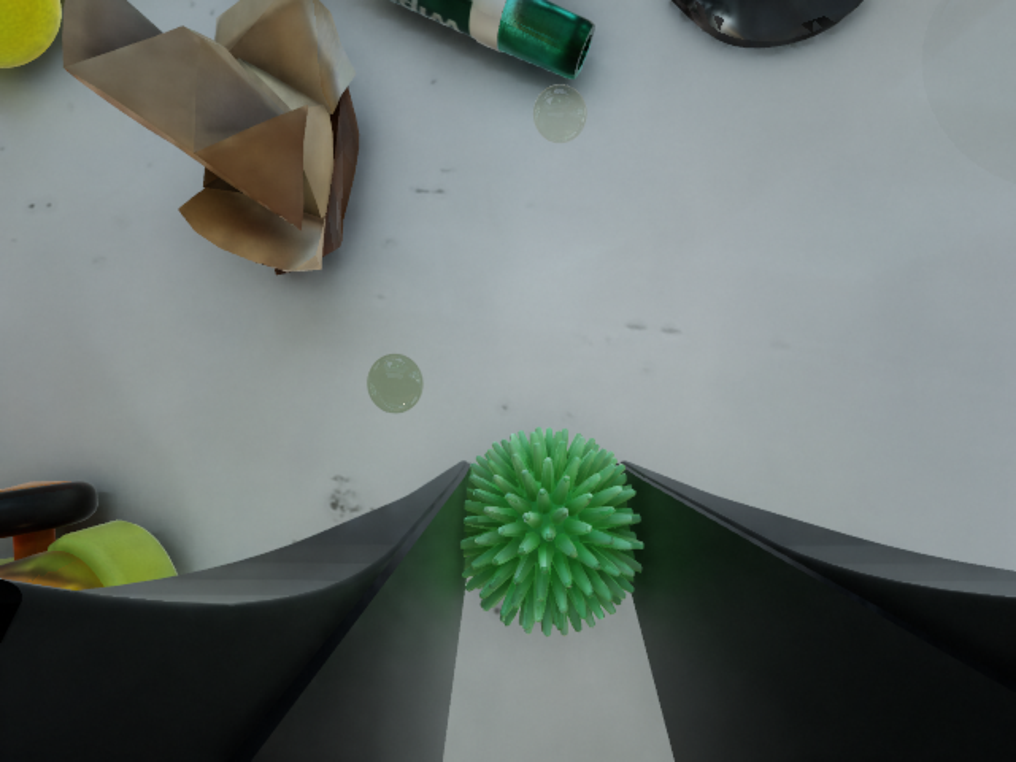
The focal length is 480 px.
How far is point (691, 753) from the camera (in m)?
0.070
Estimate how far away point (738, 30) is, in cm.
16.6
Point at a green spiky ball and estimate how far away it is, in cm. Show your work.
Location: (532, 556)
Edge pixels: (542, 631), (565, 428)
Size in pixels = sqrt((565 - 542)^2 + (631 - 428)^2) = 204 px
Real size: about 3.8 cm
Distance from the camera = focal length * real size / size in pixels = 480 * 3.8 / 204 = 8.9 cm
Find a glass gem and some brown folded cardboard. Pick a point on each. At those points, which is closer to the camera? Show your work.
Glass gem: pixel (402, 386), depth: about 15.3 cm
Brown folded cardboard: pixel (183, 105), depth: about 9.9 cm
Compare the depths: 9.9 < 15.3
Closer to the camera: brown folded cardboard
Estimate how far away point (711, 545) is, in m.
0.061
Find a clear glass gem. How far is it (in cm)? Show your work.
Location: (562, 102)
Edge pixels: (560, 84), (560, 142)
Size in pixels = 142 - 84 = 58 px
Real size: about 1.9 cm
Distance from the camera = focal length * real size / size in pixels = 480 * 1.9 / 58 = 15.7 cm
